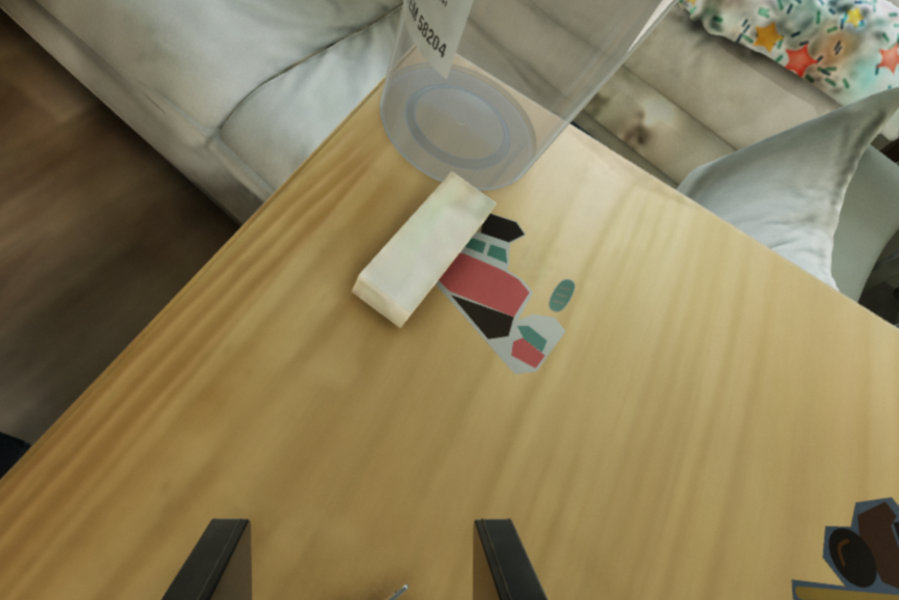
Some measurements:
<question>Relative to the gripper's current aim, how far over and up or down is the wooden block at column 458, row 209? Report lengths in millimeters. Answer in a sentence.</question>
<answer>Adjust 37 millimetres to the right and 73 millimetres up.</answer>
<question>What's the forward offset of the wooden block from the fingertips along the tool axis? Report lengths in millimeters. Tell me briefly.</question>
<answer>168 millimetres forward.</answer>
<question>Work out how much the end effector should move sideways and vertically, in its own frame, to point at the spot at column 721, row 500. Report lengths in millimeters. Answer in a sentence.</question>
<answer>To center the spot at column 721, row 500 on the tool axis, the gripper moves 142 millimetres to the right and 47 millimetres down.</answer>
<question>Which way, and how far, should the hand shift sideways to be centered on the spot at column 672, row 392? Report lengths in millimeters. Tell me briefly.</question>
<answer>Looks like 132 millimetres to the right.</answer>
